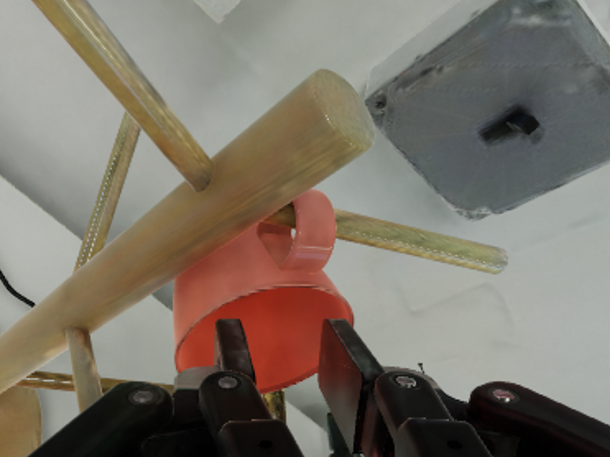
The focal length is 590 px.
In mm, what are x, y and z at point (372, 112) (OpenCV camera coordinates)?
(34, -63, 356)

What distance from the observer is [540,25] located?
305 millimetres

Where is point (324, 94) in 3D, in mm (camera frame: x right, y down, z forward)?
(3, -30, 144)

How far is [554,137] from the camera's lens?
338mm

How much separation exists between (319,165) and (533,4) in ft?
0.674

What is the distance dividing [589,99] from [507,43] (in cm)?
4.9

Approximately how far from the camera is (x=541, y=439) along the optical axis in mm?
122

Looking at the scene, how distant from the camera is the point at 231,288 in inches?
6.73

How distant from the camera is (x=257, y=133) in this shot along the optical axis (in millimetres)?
152

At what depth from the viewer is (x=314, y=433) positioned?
0.614 meters

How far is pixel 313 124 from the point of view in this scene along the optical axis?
14.2 centimetres

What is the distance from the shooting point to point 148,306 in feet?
1.715

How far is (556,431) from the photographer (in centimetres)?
12.0

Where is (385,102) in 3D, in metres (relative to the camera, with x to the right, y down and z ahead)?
(0.041, -0.067, 0.351)

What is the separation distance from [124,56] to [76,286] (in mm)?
100

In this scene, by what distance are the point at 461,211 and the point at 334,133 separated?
0.262m
